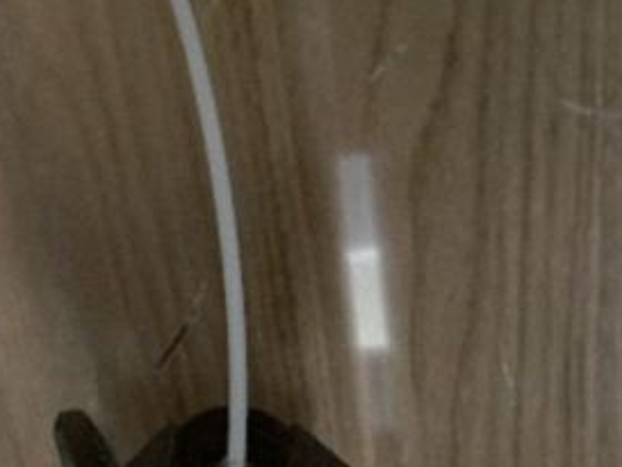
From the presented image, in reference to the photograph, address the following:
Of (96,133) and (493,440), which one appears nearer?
(96,133)

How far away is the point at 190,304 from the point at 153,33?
0.290ft

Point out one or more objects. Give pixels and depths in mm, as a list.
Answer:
- black spray nozzle (231, 461): 99 mm

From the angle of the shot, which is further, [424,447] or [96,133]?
[424,447]

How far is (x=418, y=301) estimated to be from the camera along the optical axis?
0.137m

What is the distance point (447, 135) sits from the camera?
0.124 metres

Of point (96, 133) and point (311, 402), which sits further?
point (311, 402)

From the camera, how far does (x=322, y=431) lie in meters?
0.147

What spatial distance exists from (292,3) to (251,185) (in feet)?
0.180

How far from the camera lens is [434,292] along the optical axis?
13.7cm

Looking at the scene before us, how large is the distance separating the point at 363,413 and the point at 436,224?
69 millimetres

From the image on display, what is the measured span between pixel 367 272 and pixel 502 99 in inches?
2.48

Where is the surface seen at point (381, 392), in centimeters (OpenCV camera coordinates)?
(2.0, 5.2, 14.5)

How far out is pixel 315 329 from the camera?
0.136 m

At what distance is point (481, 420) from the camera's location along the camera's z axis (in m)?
0.150

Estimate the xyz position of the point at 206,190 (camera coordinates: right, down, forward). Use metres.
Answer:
(-0.035, -0.014, 0.120)

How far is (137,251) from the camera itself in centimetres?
12.3

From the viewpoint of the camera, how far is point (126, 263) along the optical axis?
0.123 m
